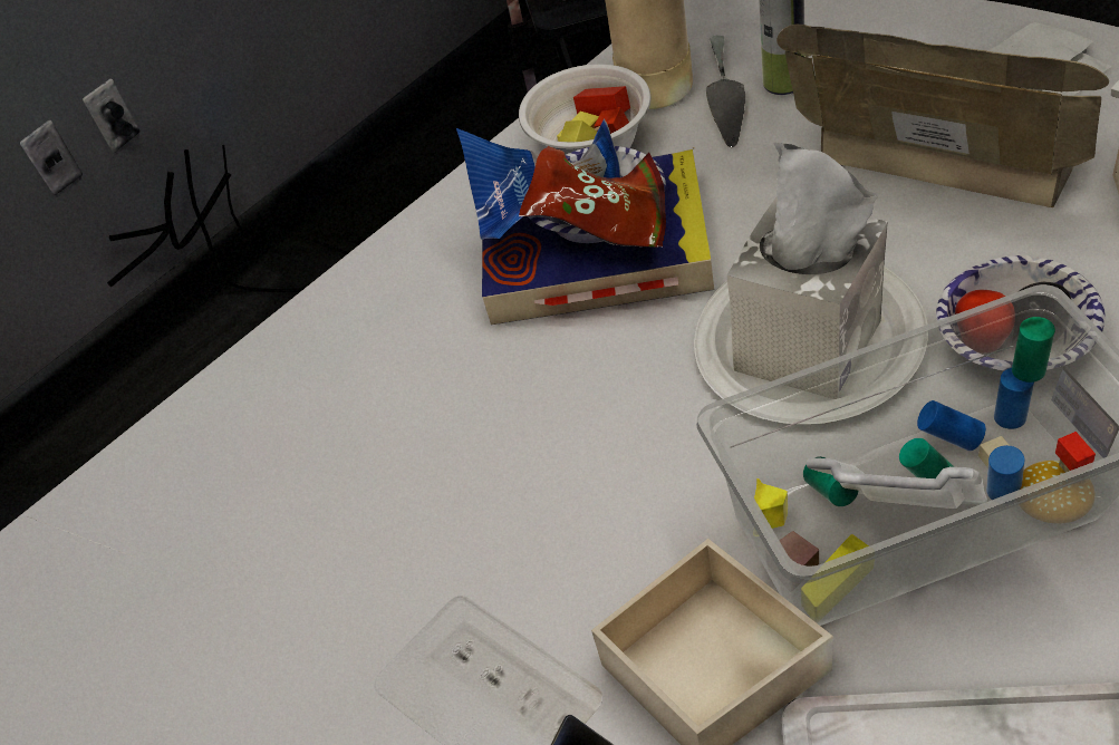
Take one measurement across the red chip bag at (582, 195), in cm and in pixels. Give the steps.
Physical size ≈ 14.1 cm
Opposite edges: (526, 192), (664, 201)
Size in the image = sqrt((664 - 526)^2 + (201 - 192)^2) = 138 px
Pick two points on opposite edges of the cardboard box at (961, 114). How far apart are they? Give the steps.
Physical size ≈ 31.3 cm
Opposite edges: (791, 81), (1096, 141)
Size in the image = sqrt((1096 - 791)^2 + (141 - 81)^2) = 311 px
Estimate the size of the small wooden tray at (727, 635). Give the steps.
Physical size ≈ 14.4 cm
Opposite edges: (659, 576), (769, 717)
Size in the image = sqrt((769 - 659)^2 + (717 - 576)^2) = 179 px
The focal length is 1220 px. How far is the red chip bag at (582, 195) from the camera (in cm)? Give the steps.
Depth = focal length * physical size / size in the image = 1220 * 14.1 / 138 = 124.7 cm
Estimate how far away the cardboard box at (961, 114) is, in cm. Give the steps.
Depth = focal length * physical size / size in the image = 1220 * 31.3 / 311 = 122.8 cm
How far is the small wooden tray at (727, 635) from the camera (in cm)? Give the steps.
Depth = focal length * physical size / size in the image = 1220 * 14.4 / 179 = 98.1 cm
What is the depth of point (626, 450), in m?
1.184
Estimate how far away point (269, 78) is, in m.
2.529
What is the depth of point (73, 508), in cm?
126.2
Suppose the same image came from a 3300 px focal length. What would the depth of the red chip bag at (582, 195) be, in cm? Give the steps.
Depth = focal length * physical size / size in the image = 3300 * 14.1 / 138 = 337.2 cm
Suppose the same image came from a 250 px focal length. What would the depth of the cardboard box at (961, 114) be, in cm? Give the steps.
Depth = focal length * physical size / size in the image = 250 * 31.3 / 311 = 25.2 cm
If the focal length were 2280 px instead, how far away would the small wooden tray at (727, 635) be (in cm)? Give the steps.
Depth = focal length * physical size / size in the image = 2280 * 14.4 / 179 = 183.4 cm
